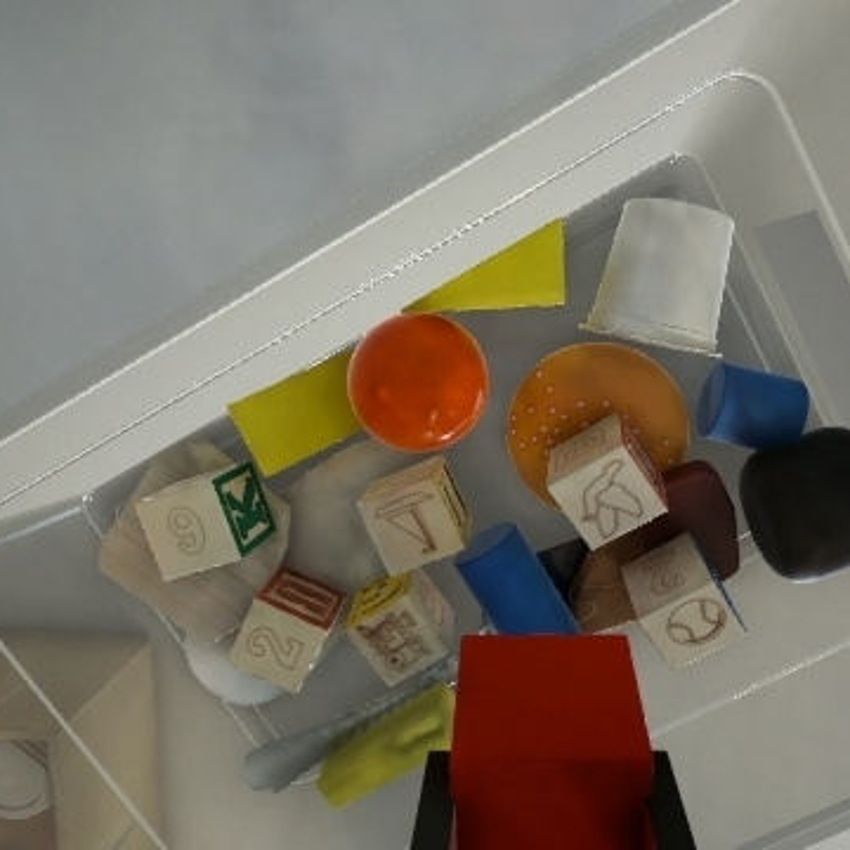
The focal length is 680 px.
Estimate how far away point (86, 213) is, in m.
0.258
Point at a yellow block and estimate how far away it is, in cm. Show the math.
Location: (305, 423)
Edge pixels: (290, 375), (325, 446)
Size in pixels = sqrt((325 - 290)^2 + (446 - 375)^2) = 79 px
Real size: about 2.9 cm
Distance = focal length * real size / size in pixels = 680 * 2.9 / 79 = 25.0 cm
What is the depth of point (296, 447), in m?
0.247
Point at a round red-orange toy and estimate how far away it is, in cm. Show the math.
Location: (440, 386)
Edge pixels: (368, 331), (467, 430)
Size in pixels = sqrt((467 - 368)^2 + (430 - 331)^2) = 140 px
Real size: about 4.7 cm
Distance = focal length * real size / size in pixels = 680 * 4.7 / 140 = 22.8 cm
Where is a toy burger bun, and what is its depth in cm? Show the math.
Location: (558, 397)
Edge pixels: (509, 450), (677, 384)
Size in pixels = sqrt((677 - 509)^2 + (450 - 384)^2) = 180 px
Real size: about 6.8 cm
Distance = focal length * real size / size in pixels = 680 * 6.8 / 180 = 25.7 cm
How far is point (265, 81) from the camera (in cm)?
24.7
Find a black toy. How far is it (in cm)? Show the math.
Location: (822, 489)
Edge pixels: (797, 441), (846, 568)
Size in pixels = sqrt((846 - 797)^2 + (568 - 441)^2) = 136 px
Real size: about 4.6 cm
Distance = focal length * real size / size in pixels = 680 * 4.6 / 136 = 23.0 cm
